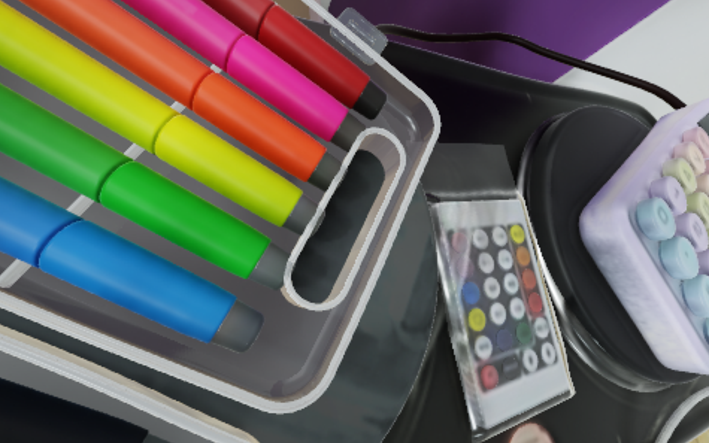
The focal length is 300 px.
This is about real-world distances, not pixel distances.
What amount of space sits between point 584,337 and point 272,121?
15.6 cm

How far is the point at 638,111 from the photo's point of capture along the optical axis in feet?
0.727

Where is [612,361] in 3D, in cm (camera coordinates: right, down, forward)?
(11.8, 6.5, 13.2)

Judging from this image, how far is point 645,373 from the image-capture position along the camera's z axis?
5.12 inches

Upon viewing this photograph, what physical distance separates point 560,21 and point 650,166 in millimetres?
396

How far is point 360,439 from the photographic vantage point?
0.078 m

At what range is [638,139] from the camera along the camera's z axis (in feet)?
0.604

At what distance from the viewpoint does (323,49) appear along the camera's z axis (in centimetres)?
9.1

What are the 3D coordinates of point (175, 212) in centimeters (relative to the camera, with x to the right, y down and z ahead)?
(-3.7, -0.1, 6.5)

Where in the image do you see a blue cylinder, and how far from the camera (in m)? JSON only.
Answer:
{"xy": [197, 306], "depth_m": 0.061}

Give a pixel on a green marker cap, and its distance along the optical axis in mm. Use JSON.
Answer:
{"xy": [257, 255], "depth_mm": 68}

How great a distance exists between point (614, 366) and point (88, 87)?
0.688 feet

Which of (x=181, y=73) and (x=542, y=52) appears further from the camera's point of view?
(x=542, y=52)

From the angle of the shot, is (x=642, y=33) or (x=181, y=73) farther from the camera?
(x=642, y=33)

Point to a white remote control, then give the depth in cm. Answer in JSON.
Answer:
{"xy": [529, 360], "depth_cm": 11.3}

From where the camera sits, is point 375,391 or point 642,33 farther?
point 642,33

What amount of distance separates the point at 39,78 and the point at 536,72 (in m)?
0.541

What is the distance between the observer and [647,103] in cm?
33.5

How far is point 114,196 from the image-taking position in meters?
0.062

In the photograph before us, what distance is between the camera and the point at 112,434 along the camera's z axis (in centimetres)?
5.3
